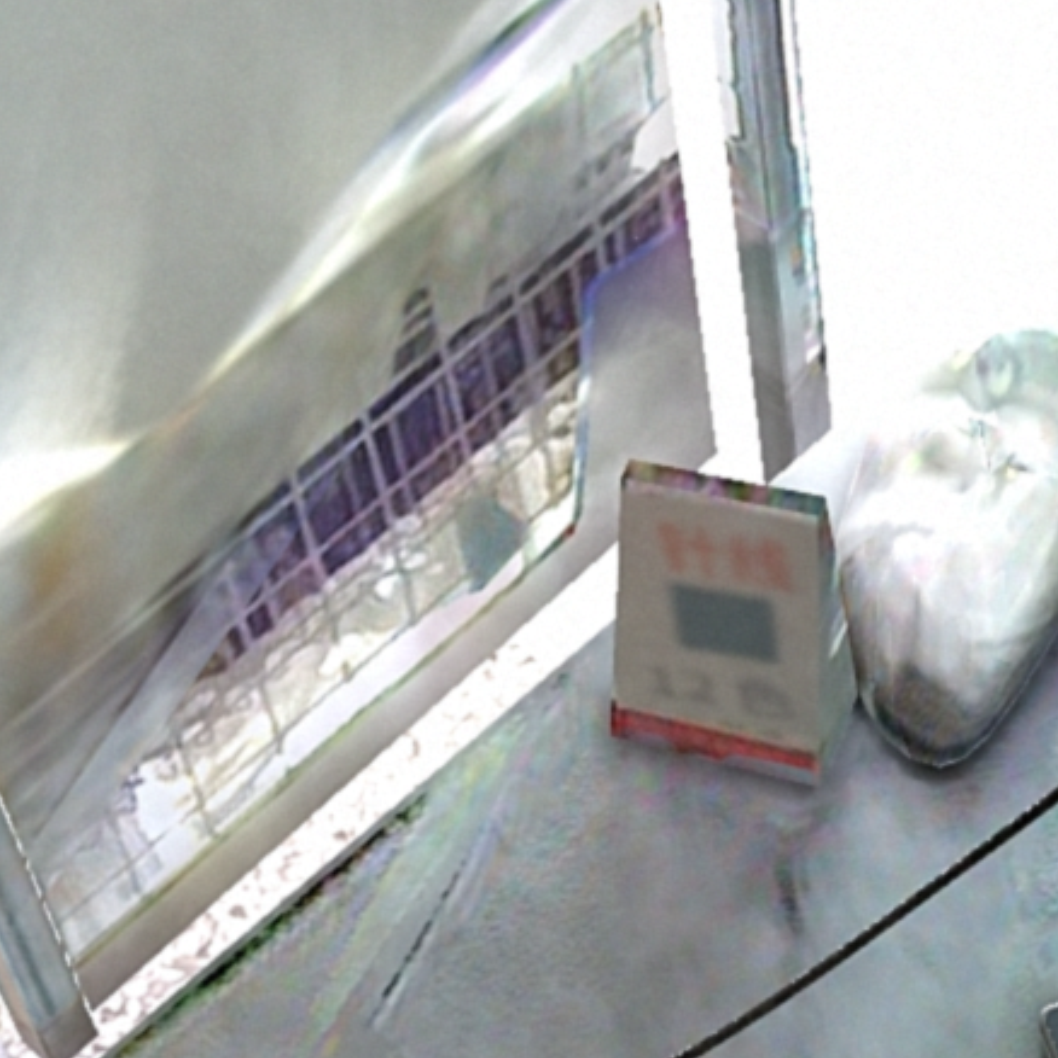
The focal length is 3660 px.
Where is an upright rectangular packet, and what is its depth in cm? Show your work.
Location: (750, 672)
Opposite edges: (616, 618), (847, 628)
Size in pixels = √((847 - 616)² + (628 - 618)²) = 231 px
Actual size ≈ 11.3 cm
Distance = focal length × actual size / size in pixels = 3660 × 11.3 / 231 = 179.0 cm
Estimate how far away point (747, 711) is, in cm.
180.8
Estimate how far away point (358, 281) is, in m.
1.728
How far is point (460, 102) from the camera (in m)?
1.708
